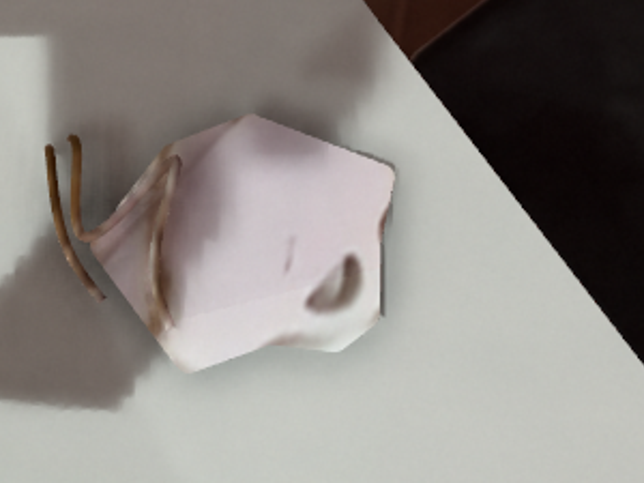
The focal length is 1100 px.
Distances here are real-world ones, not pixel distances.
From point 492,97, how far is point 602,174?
0.115 metres

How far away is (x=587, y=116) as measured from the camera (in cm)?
97.3

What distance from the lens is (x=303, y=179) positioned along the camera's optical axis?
0.226 metres

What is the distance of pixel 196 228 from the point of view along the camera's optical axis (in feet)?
0.748

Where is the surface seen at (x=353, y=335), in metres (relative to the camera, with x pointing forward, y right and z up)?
(0.223, 0.006, -0.019)

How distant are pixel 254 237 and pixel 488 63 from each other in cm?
79.0

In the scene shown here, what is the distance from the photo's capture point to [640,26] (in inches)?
38.25

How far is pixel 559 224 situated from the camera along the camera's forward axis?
3.184 feet

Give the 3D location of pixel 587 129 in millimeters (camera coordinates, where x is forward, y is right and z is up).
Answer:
(972, 227, 96)

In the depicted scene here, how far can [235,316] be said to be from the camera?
22.6cm

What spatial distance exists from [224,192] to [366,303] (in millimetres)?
37

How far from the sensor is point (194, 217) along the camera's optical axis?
0.228m

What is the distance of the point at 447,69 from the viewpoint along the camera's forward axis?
0.988m

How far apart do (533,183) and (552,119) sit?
58 mm

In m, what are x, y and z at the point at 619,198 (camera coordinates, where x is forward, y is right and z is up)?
(0.966, 0.253, 0.037)

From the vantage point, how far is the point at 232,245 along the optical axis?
8.93 inches
